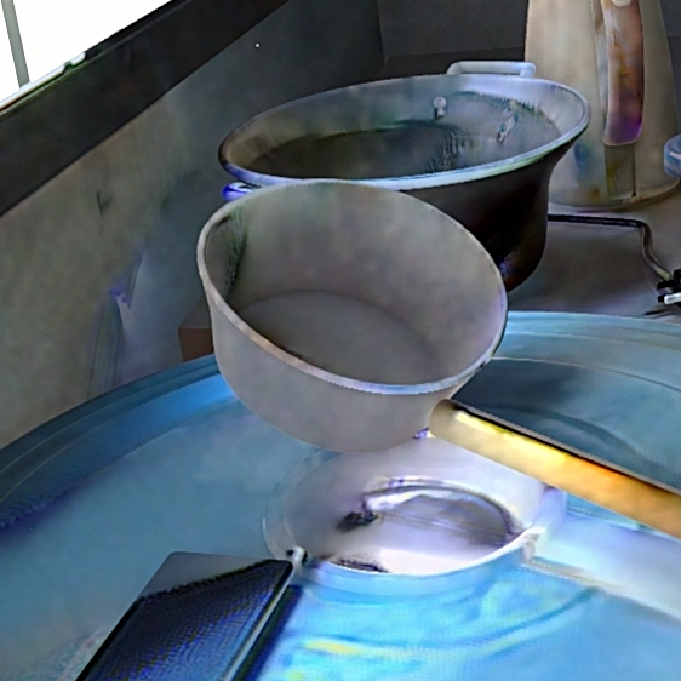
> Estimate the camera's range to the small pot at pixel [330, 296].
941 millimetres.
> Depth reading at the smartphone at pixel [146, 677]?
669 millimetres.
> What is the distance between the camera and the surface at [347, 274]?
936 millimetres.
